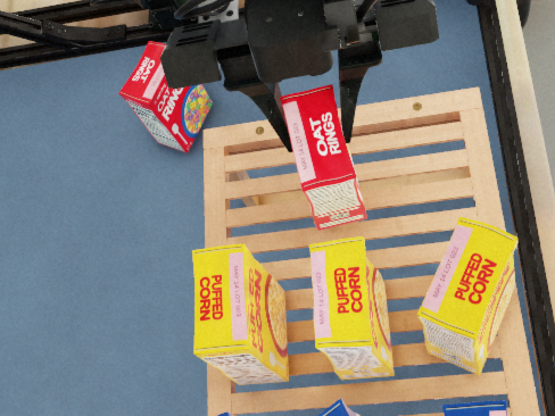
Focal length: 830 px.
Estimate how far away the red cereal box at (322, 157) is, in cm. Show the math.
Actual size ≈ 3.9 cm
Edge pixels: (295, 165), (350, 150)
Apparent size = √((350 - 295)² + (165 - 150)²) = 57 px
Depth = focal length × actual size / apparent size = 830 × 3.9 / 57 = 56.8 cm
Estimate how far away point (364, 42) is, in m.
0.567
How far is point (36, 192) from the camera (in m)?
1.011
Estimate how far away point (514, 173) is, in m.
0.849
